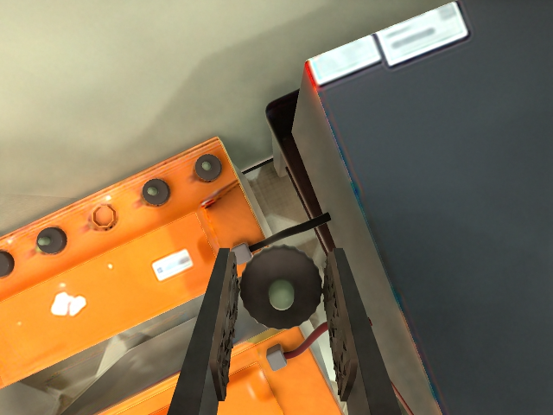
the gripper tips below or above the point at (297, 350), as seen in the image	Above.
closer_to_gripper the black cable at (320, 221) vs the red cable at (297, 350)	The black cable.
